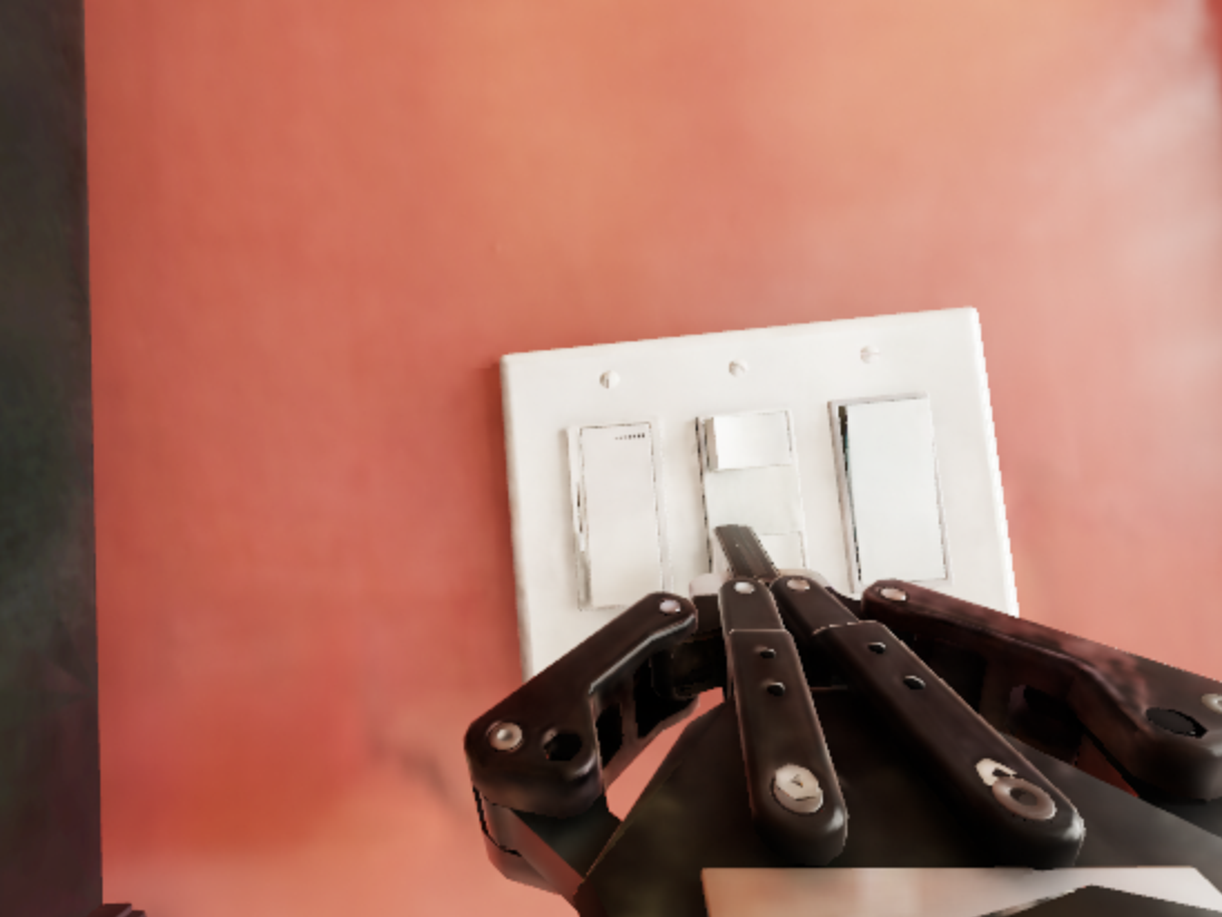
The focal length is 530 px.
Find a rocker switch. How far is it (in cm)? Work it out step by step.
Position in the image: (890, 433)
Endpoints: (849, 495), (934, 488)
Apparent span = √((934 - 849)² + (495 - 488)²) = 85 px
Real span ≈ 2.8 cm
Distance from the camera = focal length × real span / apparent span = 530 × 2.8 / 85 = 17.5 cm
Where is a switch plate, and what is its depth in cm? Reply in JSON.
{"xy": [774, 373], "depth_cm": 18.5}
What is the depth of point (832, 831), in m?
0.064
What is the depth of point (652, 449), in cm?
18.4
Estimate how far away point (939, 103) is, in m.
0.195
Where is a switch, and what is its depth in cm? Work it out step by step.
Position in the image: (761, 447)
Endpoints: (706, 445), (789, 437)
Apparent span = √((789 - 706)² + (445 - 437)²) = 83 px
Real span ≈ 2.9 cm
Distance from the camera = focal length × real span / apparent span = 530 × 2.9 / 83 = 18.5 cm
